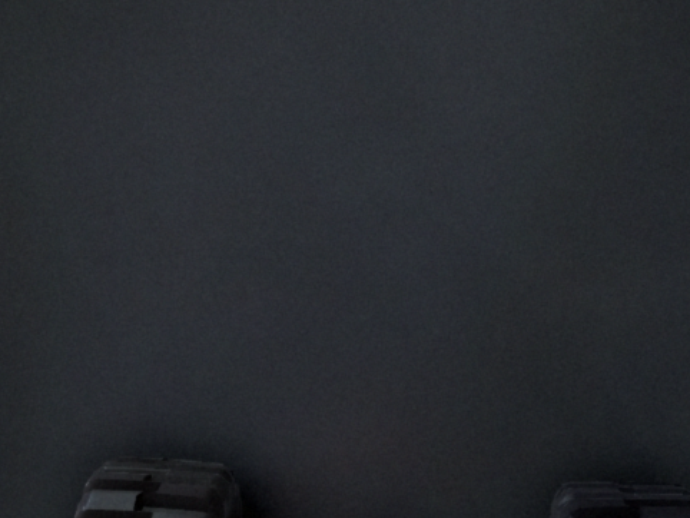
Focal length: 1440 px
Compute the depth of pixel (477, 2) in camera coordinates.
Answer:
about 11.6 centimeters
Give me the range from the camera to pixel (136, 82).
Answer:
about 12.1 centimeters
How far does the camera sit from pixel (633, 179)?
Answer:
about 12.1 centimeters
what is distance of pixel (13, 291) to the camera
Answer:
about 12.8 centimeters
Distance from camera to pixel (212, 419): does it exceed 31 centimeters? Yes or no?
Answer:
no
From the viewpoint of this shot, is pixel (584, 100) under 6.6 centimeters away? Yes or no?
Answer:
no
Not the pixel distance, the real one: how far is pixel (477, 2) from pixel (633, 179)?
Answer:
about 2.0 centimeters
